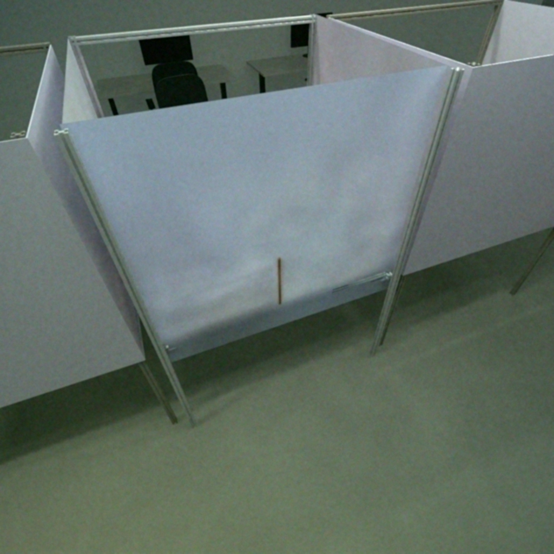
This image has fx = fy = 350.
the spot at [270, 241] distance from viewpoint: 1.37 metres
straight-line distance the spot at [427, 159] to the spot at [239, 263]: 0.83 metres
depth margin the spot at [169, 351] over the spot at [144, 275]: 0.33 metres
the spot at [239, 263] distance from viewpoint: 1.38 metres
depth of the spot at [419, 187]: 1.43 metres
